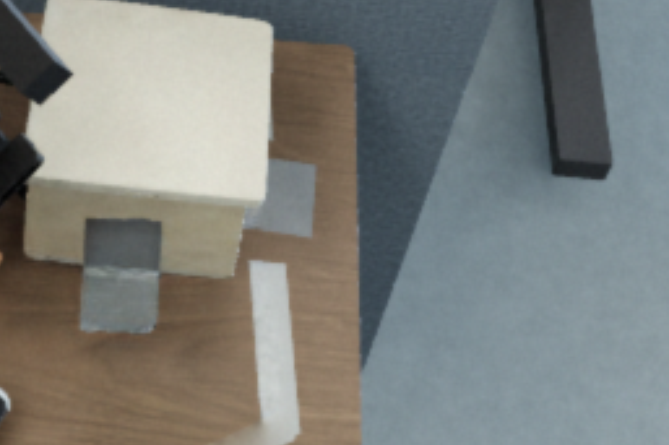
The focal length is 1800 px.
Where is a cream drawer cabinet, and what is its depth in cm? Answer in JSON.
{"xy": [162, 113], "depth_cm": 114.8}
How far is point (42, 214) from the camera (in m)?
1.138
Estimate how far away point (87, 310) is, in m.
1.158
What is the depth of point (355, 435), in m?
1.143
